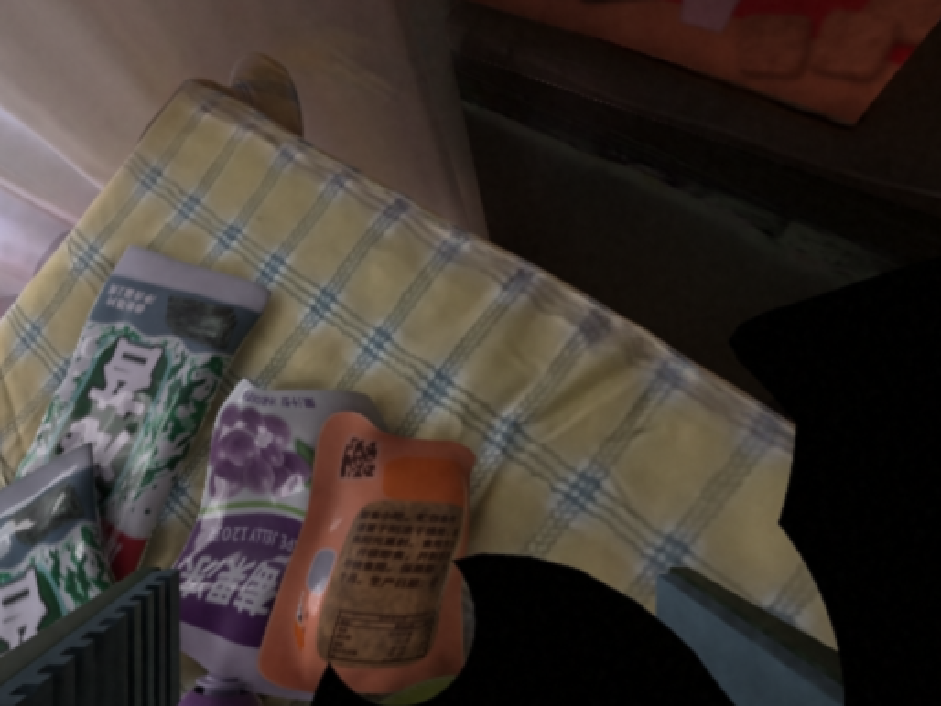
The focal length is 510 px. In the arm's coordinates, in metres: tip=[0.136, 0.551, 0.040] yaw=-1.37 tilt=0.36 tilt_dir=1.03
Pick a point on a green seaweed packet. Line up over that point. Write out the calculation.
Green seaweed packet: at (162, 331)
Spot straight below the gripper: (471, 582)
Error right in the picture ≈ -0.122 m
Error up in the picture ≈ 0.093 m
Picture right, in the arm's axes = (cos(yaw), sin(yaw)) = (cos(-1.37), sin(-1.37)) = (0.199, -0.980)
Picture up, in the arm's axes = (-sin(yaw), cos(yaw)) = (0.980, 0.199)
Move = error right × picture right + error up × picture up = -0.122 × (0.199, -0.980) + 0.093 × (0.980, 0.199) = (0.067, 0.138) m
New position = tip + move = (0.136, 0.551) + (0.067, 0.138) = (0.203, 0.689) m
Length of the move = √(0.067² + 0.138²) = 0.153 m
Lined up to begin with (within 0.02 m)? 0.153 ≥ 0.02, so no
